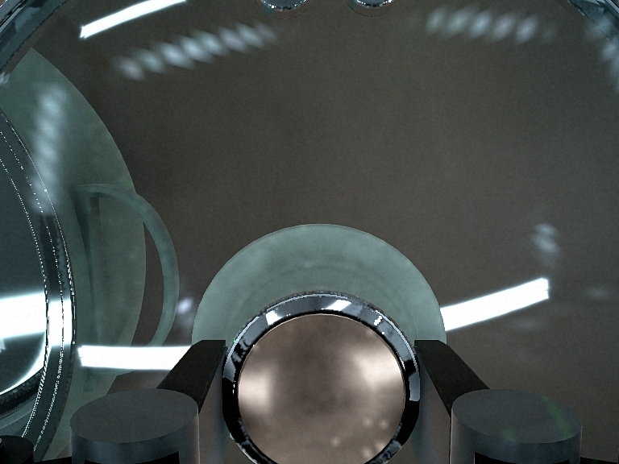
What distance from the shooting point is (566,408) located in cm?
9.0

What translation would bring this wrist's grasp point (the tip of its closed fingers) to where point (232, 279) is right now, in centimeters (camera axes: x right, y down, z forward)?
(-2.0, -2.3, 0.8)

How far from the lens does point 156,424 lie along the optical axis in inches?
3.33

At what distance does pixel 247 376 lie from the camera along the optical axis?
0.119m

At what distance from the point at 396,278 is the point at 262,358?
4.1 cm

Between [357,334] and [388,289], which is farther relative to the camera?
[388,289]

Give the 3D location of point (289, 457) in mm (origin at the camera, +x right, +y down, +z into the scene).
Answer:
(-4, 44, 121)

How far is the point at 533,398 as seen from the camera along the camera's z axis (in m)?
0.093

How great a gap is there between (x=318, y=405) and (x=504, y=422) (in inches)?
1.69

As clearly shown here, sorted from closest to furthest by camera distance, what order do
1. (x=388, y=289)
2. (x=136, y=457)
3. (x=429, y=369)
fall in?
(x=136, y=457) → (x=429, y=369) → (x=388, y=289)

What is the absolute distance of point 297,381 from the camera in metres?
0.119

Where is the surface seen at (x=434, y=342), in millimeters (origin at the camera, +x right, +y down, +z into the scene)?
(26, 23, 130)

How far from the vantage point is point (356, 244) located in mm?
143

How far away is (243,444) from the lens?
12.3 centimetres

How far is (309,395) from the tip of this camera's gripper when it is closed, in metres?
0.017

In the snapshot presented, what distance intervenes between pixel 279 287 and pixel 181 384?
0.036 metres

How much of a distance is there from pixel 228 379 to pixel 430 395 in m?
0.039

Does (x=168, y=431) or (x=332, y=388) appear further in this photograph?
(x=332, y=388)

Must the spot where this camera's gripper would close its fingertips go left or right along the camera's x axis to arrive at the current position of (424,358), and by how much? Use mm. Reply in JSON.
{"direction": "right", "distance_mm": 20}

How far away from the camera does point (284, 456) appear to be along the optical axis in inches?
4.78

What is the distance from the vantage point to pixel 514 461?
0.080 metres

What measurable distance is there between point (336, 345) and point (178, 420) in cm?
4.0

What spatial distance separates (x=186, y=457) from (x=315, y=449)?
0.042m

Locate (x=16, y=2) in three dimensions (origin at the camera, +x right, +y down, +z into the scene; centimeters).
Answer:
(-7.4, -5.8, 15.7)

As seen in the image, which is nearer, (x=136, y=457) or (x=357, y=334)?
(x=136, y=457)

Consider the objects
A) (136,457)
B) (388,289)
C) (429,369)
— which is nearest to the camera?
(136,457)
